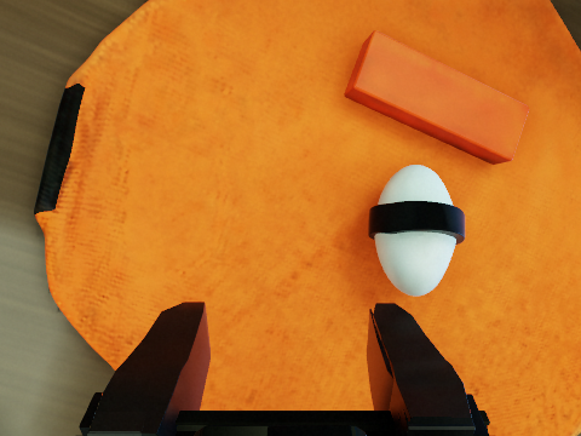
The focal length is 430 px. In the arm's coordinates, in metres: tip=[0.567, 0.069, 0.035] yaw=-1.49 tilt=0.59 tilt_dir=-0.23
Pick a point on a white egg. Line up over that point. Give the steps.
White egg: at (418, 201)
Going straight down, the gripper lands at: (266, 294)
Offset right in the picture ≈ 0.057 m
Offset up in the picture ≈ 0.040 m
Picture right, in the arm's axes = (cos(yaw), sin(yaw)) = (cos(-1.49), sin(-1.49)) = (0.081, -0.997)
Picture up, in the arm's axes = (-sin(yaw), cos(yaw)) = (0.997, 0.081)
Move = offset right × picture right + offset up × picture up = 0.057 × (0.081, -0.997) + 0.040 × (0.997, 0.081) = (0.044, -0.054) m
Target = tip + move = (0.567, 0.069) + (0.044, -0.054) = (0.611, 0.015) m
Distance to move = √(0.044² + (-0.054)²) = 0.070 m
Lined up before the move (within 0.02 m)? 0.070 ≥ 0.02, so no
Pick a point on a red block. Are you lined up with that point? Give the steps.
Red block: at (407, 98)
Going straight down, the gripper lands at: (266, 294)
Offset right in the picture ≈ 0.063 m
Offset up in the picture ≈ 0.088 m
Picture right, in the arm's axes = (cos(yaw), sin(yaw)) = (cos(-1.49), sin(-1.49)) = (0.081, -0.997)
Picture up, in the arm's axes = (-sin(yaw), cos(yaw)) = (0.997, 0.081)
Move = offset right × picture right + offset up × picture up = 0.063 × (0.081, -0.997) + 0.088 × (0.997, 0.081) = (0.093, -0.056) m
Target = tip + move = (0.567, 0.069) + (0.093, -0.056) = (0.660, 0.013) m
Distance to move = √(0.093² + (-0.056)²) = 0.109 m
Lined up (within 0.02 m)? 0.109 ≥ 0.02, so no
